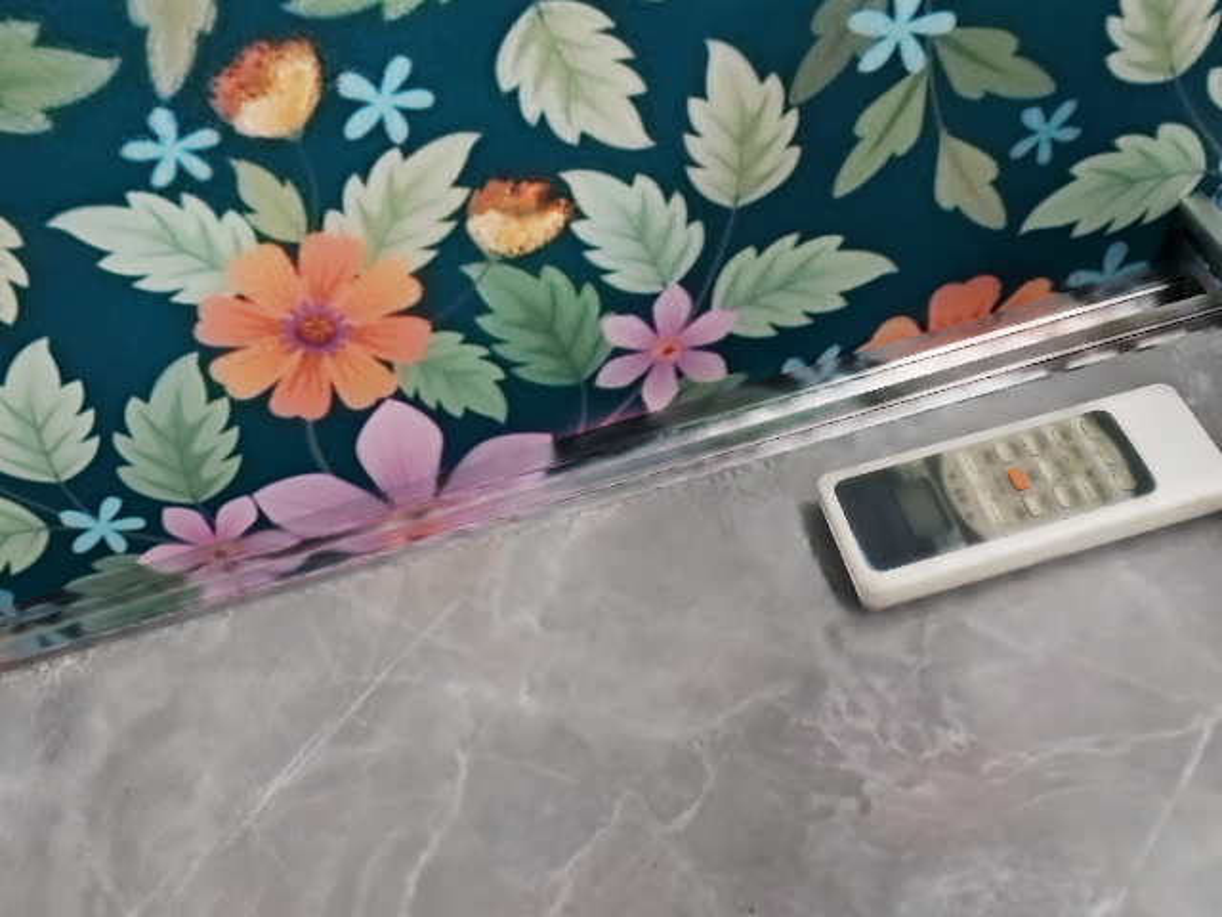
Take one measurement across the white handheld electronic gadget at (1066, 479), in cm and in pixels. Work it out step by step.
Physical span ~ 13.4 cm
Edge pixels: (838, 545), (1210, 439)
Span in the image = sqrt((1210 - 838)**2 + (545 - 439)**2) = 387 px
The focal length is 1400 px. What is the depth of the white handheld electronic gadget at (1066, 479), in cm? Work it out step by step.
Depth = focal length * physical span / span in the image = 1400 * 13.4 / 387 = 48.5 cm
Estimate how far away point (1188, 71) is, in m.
0.55
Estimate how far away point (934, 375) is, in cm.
57.1
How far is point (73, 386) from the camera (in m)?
0.54
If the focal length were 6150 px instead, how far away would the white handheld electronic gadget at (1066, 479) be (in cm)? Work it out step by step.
Depth = focal length * physical span / span in the image = 6150 * 13.4 / 387 = 212.9 cm
